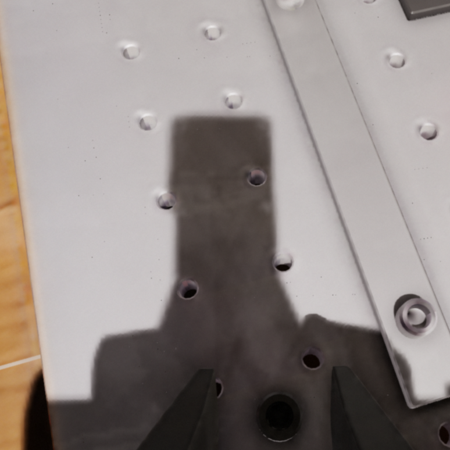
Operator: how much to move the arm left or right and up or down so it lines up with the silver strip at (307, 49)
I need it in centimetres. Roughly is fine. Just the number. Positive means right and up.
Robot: (1, 4)
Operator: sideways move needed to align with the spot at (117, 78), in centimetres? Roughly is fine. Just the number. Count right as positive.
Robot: -5
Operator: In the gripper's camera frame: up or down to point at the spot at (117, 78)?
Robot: up
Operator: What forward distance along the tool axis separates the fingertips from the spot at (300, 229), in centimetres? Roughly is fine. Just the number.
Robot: 5
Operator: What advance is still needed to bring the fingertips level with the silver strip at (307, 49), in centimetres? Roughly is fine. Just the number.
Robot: 9
